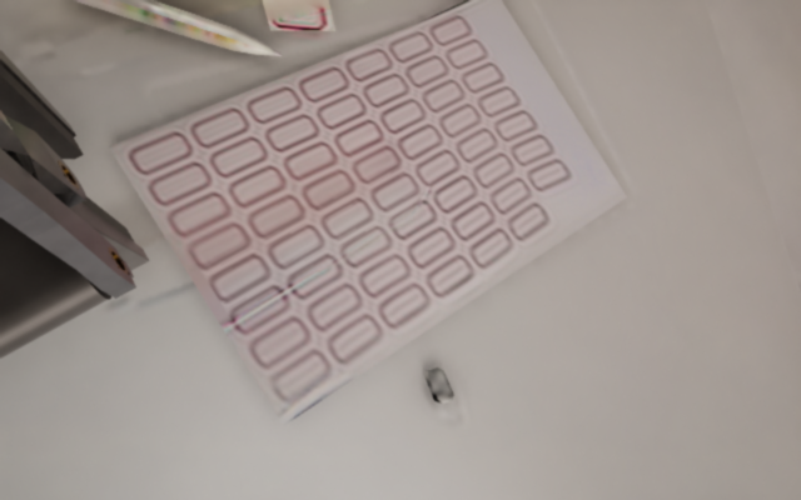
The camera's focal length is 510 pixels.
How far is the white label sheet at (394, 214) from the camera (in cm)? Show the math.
True span: about 12.4 cm
Edge pixels: (302, 69), (455, 311)
Span in pixels = sqrt((455 - 302)^2 + (311 - 69)^2) = 286 px
Depth = focal length * true span / span in pixels = 510 * 12.4 / 286 = 22.1 cm
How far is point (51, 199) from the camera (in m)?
0.076
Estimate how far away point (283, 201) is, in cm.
20.6
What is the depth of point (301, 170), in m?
0.212
